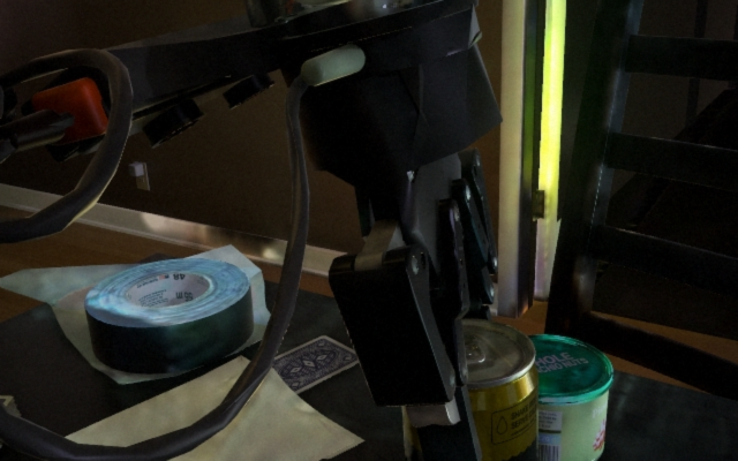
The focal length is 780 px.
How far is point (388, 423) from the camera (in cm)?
61.3
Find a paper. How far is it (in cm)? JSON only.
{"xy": [65, 291], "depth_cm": 84.0}
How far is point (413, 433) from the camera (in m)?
0.32
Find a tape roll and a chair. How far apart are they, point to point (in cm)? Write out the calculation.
Tape roll: at (202, 312), depth: about 69.7 cm
Chair: at (684, 60), depth: about 97.6 cm
Gap across the image: about 61.4 cm
Depth gap = 97.6 - 69.7 = 27.9 cm
Total distance = sqrt(gap across the image^2 + depth gap^2) = sqrt(61.4^2 + 27.9^2) = 67.4 cm
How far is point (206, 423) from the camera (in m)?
0.13
